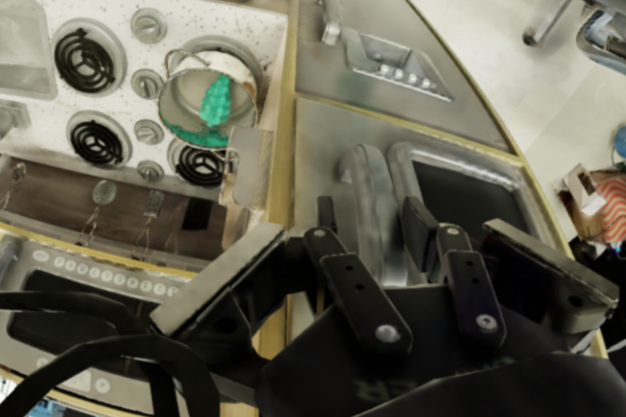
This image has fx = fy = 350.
Input: If the gripper were to line up with the teal toy at <215, 103>, would it shift left or right?
Output: left
Input: Quick check: fingertips to the teal toy at <215, 103>, along the approach axis, how far? In cm, please. A rough figure will do.
Output: 28 centimetres
Input: Estimate the straight-line distance from the gripper tips to the spot at <422, 128>. In cm, please. A rough figure will do.
Output: 16 centimetres
Input: How far left/right must the TCP travel to sit in line with the spot at <201, 135>? In cm, please. A rough figure will do.
Output: left: 17 centimetres
Input: How far does the spot at <124, 8> lie from the point of view of this shot? In cm, please. A rough figure will do.
Output: 38 centimetres
